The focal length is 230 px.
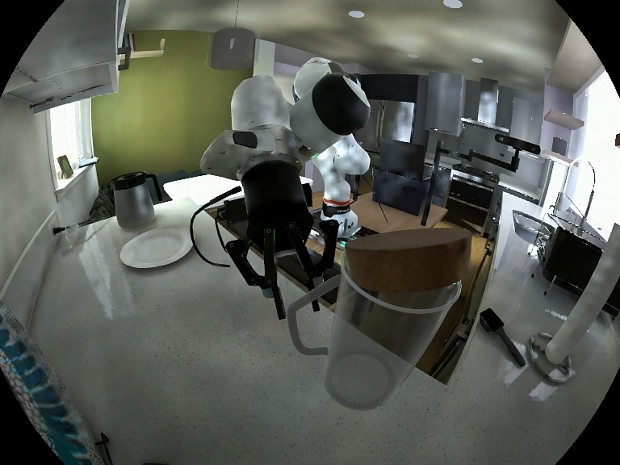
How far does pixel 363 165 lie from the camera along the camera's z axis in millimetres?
850

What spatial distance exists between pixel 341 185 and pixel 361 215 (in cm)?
46.1

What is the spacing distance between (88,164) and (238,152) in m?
1.90

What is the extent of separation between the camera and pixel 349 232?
1053mm

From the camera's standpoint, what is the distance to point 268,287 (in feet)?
0.84

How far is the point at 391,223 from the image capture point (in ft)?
4.21

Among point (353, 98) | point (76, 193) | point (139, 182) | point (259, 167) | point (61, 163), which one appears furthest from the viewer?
point (76, 193)

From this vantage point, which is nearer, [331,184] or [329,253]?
[329,253]

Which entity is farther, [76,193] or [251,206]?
[76,193]

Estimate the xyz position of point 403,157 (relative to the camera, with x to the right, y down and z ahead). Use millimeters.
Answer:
(588, -476, 1336)

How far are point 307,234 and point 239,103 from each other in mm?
206

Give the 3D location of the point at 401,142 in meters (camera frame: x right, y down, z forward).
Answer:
(0.566, -0.556, 1.290)

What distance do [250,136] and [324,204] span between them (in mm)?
761

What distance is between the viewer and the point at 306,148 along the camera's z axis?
35.1 centimetres

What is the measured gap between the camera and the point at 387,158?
143.0 centimetres

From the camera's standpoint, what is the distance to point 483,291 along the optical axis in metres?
0.54

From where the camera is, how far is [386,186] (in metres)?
1.49
